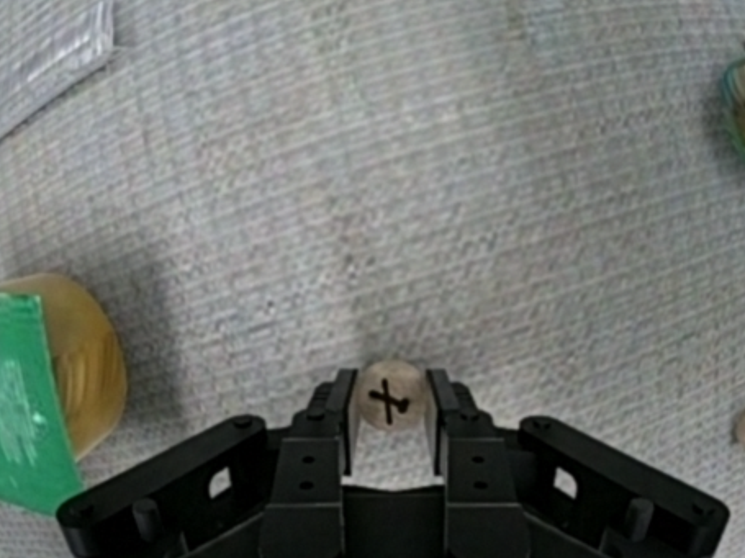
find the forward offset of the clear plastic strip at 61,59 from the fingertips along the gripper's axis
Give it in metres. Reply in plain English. The remaining forward travel before the fingers are even with the clear plastic strip at 61,59 is 0.017 m.
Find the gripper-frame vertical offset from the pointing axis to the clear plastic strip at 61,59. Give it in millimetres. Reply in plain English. The up/down offset of the clear plastic strip at 61,59 from the tool axis, in the gripper's frame, is 141 mm up.
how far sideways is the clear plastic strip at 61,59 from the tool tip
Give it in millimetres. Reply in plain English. The lateral offset of the clear plastic strip at 61,59 from the gripper fingertips is 144 mm left.
